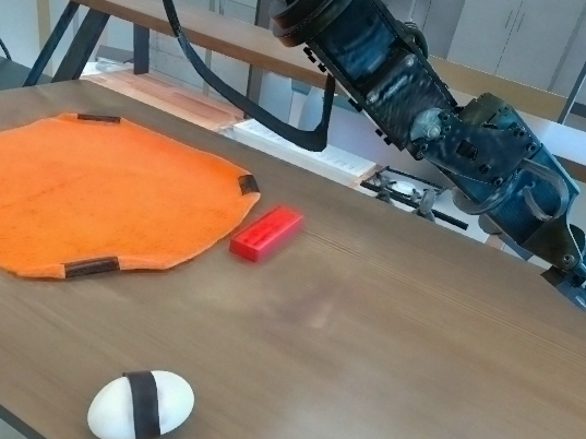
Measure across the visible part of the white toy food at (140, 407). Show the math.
Physical size ~ 5.2 cm
Edges: (90, 404), (190, 410)
Size in pixels = sqrt((190 - 90)**2 + (410 - 404)**2) = 100 px
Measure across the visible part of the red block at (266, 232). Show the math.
Physical size ~ 3.2 cm
Edges: (256, 220), (277, 246)
Size in pixels = sqrt((277 - 256)**2 + (246 - 220)**2) = 33 px
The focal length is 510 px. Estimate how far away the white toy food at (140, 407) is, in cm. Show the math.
Distance = focal length * physical size / size in pixels = 510 * 5.2 / 100 = 26.5 cm
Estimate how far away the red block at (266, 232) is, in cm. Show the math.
Distance = focal length * physical size / size in pixels = 510 * 3.2 / 33 = 49.5 cm
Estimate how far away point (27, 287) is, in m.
0.366
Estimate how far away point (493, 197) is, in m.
0.279
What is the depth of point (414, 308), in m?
0.437
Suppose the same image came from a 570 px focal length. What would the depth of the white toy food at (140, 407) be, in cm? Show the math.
Distance = focal length * physical size / size in pixels = 570 * 5.2 / 100 = 29.6 cm
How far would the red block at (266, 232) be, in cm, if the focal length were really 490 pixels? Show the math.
Distance = focal length * physical size / size in pixels = 490 * 3.2 / 33 = 47.5 cm
